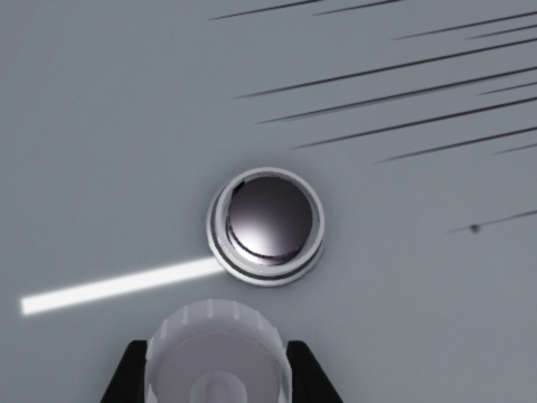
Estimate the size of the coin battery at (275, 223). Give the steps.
Actual span ≈ 2.0 cm
Edges: (239, 187), (299, 247)
Span in pixels = √((299 - 239)² + (247 - 187)²) = 85 px
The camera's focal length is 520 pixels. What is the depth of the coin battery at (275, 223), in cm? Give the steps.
Distance = focal length · actual span / span in pixels = 520 · 2.0 / 85 = 12.2 cm
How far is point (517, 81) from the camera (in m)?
0.14
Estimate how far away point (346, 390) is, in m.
0.12
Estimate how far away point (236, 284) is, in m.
0.13
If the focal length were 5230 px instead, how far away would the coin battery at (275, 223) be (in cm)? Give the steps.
Distance = focal length · actual span / span in pixels = 5230 · 2.0 / 85 = 123.1 cm
